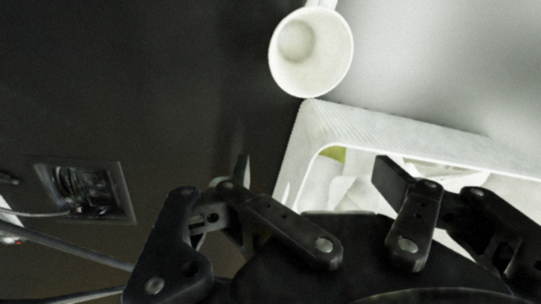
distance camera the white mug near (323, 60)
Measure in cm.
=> 28.4 cm
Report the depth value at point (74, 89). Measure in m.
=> 0.336 m
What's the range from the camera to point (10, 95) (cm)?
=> 33.7 cm
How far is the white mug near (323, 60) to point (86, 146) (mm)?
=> 397 mm
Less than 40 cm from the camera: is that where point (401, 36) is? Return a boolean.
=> true
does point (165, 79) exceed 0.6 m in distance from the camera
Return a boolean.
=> false
